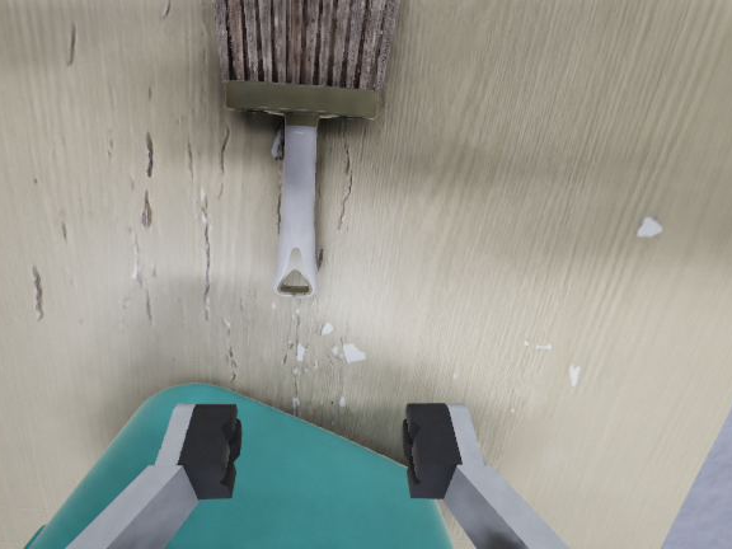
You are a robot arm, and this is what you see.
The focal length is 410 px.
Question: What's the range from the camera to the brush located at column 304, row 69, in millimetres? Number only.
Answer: 192

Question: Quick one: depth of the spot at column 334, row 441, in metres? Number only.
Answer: 0.268

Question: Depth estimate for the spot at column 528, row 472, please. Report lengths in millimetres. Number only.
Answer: 318

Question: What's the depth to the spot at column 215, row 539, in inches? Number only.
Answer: 6.7

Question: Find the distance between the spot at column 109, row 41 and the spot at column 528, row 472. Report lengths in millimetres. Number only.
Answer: 380

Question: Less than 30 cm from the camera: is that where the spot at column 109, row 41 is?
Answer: Yes.

